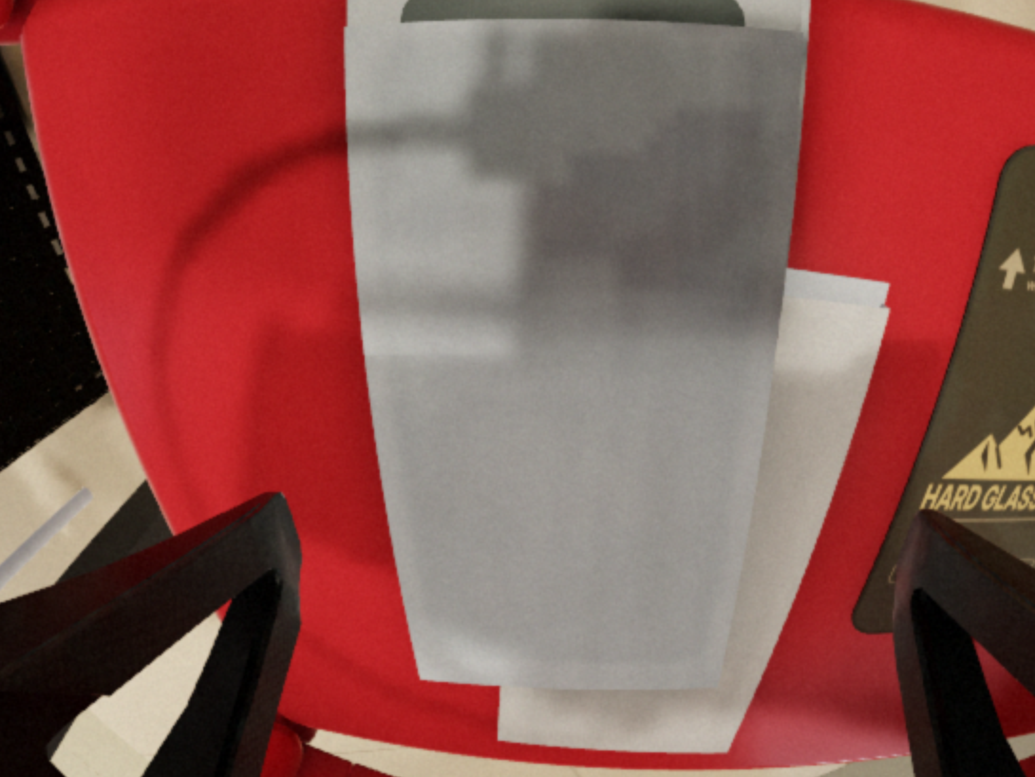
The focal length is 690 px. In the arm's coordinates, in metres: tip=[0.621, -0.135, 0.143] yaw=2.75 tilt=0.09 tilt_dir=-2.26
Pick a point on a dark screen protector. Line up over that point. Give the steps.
Dark screen protector: pixel (990, 415)
Going straight down, the gripper lands at: (593, 406)
Error right in the image ~ 0.103 m
Error up in the image ~ -0.011 m
Image right, in the arm's axes = (cos(yaw), sin(yaw)) = (cos(2.75), sin(2.75)) = (-0.924, 0.382)
Image up, in the arm's axes = (-sin(yaw), cos(yaw)) = (-0.382, -0.924)
Move = error right * image right + error up * image up = 0.103 * (-0.924, 0.382) + (-0.011) * (-0.382, -0.924) = (-0.091, 0.050) m
New position = tip + move = (0.621, -0.135) + (-0.091, 0.050) = (0.530, -0.085) m
Distance to move = sqrt((-0.091)**2 + 0.050**2) = 0.104 m
Lined up to begin with (within 0.02 m)? 0.104 >= 0.02, so no
